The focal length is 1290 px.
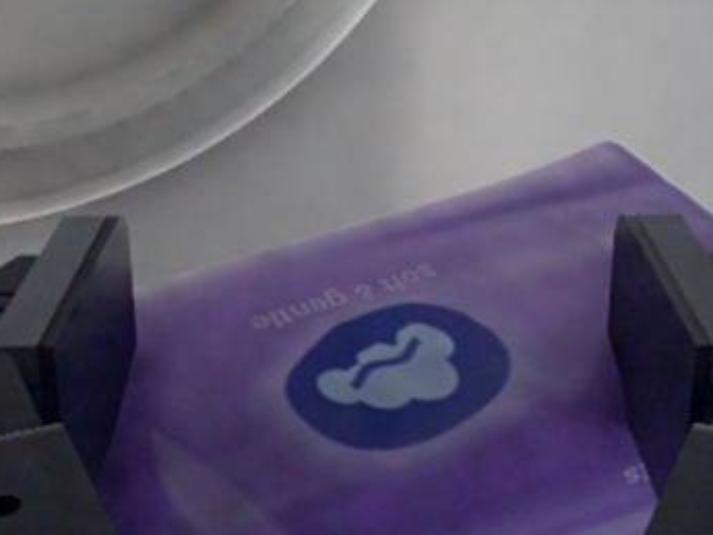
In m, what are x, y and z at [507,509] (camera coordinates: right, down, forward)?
(0.017, 0.026, 0.142)

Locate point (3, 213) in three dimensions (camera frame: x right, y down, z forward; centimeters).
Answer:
(-5.8, -0.9, 21.1)

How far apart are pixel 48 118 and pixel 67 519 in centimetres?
11.4

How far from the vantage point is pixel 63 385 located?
12.3cm

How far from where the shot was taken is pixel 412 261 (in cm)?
17.3

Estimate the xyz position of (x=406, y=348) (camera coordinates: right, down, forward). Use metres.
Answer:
(0.006, 0.010, 0.157)

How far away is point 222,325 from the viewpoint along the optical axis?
163 millimetres

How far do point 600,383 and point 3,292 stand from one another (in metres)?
0.07

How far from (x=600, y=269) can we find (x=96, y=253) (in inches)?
2.71

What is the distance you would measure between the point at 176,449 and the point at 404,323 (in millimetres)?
34

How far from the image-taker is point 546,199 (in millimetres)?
187

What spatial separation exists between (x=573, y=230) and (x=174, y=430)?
0.213 feet

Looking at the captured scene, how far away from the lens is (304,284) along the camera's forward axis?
16.9 centimetres

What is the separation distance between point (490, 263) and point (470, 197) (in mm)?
18

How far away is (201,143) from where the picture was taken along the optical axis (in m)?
0.22

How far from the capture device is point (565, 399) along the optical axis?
5.89 inches

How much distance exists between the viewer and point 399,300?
166 millimetres

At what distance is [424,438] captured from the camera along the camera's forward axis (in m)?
0.14
